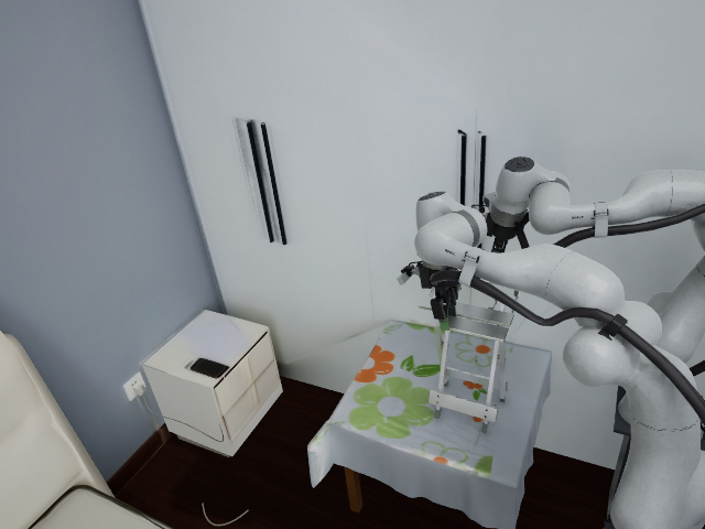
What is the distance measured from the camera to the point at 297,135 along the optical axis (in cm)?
184.6

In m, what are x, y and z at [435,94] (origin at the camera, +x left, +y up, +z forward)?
(-0.252, 0.516, 1.560)

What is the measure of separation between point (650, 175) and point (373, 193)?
88.7 cm

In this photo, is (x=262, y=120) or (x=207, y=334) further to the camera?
(x=207, y=334)

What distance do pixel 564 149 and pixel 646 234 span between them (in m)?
0.347

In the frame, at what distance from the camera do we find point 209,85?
1.902 metres

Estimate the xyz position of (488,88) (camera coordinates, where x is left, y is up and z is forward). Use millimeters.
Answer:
(-393, 508, 1486)

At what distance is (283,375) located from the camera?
2613 mm

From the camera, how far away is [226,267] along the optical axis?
238.1 centimetres

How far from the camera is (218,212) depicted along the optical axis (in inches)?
87.37

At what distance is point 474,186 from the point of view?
165.7 centimetres

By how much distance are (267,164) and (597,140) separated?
45.19 inches

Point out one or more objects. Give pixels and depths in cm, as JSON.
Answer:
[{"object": "silver metal folding stool", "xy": [422, 319], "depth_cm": 136.8}, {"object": "black phone", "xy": [208, 370], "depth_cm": 202.8}, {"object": "pale lavender sheet", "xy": [218, 343], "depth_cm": 218.0}]

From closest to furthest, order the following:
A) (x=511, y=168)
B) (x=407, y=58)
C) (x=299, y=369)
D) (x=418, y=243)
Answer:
(x=418, y=243) → (x=511, y=168) → (x=407, y=58) → (x=299, y=369)

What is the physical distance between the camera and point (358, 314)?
7.117 feet

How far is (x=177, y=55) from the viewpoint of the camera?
1.896 meters

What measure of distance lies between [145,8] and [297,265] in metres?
1.106

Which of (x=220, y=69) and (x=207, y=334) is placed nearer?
(x=220, y=69)
